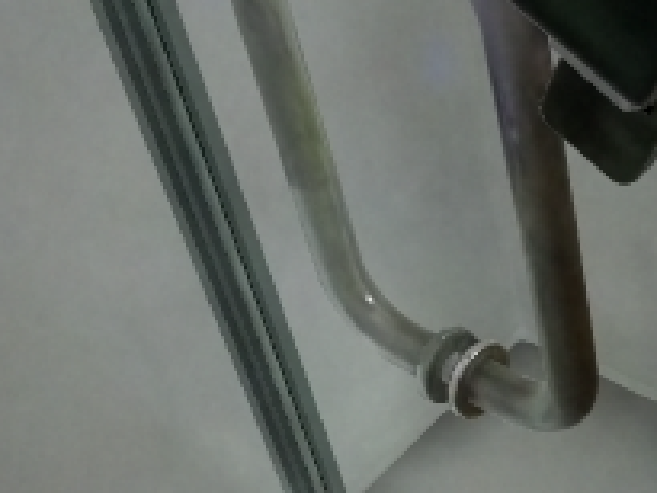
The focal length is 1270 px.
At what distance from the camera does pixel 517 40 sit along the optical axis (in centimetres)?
34.3

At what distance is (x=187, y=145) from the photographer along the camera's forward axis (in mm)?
364

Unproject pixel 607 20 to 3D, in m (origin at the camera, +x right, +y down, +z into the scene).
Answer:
(0.035, -0.029, 0.158)

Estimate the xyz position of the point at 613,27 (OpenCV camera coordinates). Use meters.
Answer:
(0.036, -0.028, 0.157)

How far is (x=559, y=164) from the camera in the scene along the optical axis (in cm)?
37.2

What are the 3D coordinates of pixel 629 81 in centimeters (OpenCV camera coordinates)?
(3.9, -2.1, 16.0)

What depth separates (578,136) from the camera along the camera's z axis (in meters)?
0.22

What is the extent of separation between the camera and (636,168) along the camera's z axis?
0.687 ft

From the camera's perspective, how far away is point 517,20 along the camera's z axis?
34.0cm

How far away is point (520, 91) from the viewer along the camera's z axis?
353 millimetres

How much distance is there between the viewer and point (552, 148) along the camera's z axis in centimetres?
36.8

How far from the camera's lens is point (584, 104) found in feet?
0.69
